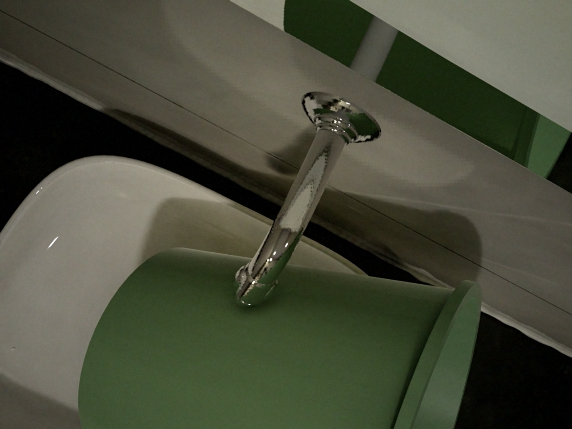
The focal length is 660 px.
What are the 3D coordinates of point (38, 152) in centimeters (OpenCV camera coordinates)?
(-30.3, -7.6, 81.1)

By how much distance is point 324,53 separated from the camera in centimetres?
44.4

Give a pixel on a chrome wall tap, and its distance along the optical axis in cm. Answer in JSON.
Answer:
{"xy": [338, 117], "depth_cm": 51.9}

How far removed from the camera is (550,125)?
1.315 feet

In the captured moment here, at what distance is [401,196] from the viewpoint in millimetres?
651

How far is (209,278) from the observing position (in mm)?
597

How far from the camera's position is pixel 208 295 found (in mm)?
577

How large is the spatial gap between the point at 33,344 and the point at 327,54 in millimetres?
496

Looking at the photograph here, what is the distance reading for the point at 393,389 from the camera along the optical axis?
0.469 metres

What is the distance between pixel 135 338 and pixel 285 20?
0.303 m

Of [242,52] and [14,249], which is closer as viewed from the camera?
[242,52]

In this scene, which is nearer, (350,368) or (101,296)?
(350,368)

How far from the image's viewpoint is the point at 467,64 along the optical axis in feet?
1.232

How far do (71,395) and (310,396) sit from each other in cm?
36.8

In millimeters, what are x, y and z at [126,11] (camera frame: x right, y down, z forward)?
(-128, -164, 534)

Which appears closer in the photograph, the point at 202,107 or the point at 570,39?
the point at 570,39

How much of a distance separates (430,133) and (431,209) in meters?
0.165

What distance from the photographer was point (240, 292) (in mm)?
535
